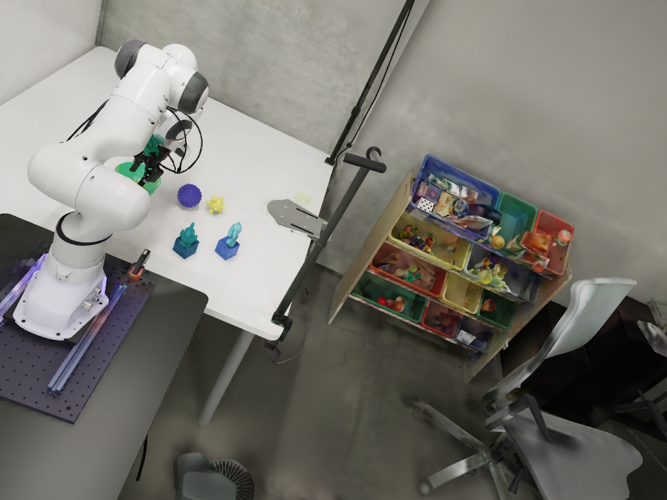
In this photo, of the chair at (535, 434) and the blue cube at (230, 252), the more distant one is the chair.
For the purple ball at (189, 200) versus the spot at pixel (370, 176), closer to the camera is the purple ball at (189, 200).
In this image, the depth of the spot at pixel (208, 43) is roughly 8.1 feet.
